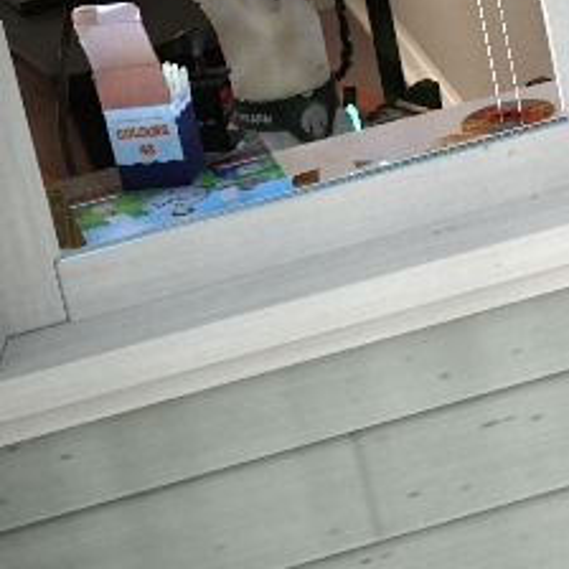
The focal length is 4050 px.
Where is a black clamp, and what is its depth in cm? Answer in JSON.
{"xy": [204, 85], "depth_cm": 392.3}
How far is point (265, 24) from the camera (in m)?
4.402
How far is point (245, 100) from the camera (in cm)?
445.0
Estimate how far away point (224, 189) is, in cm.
383.9
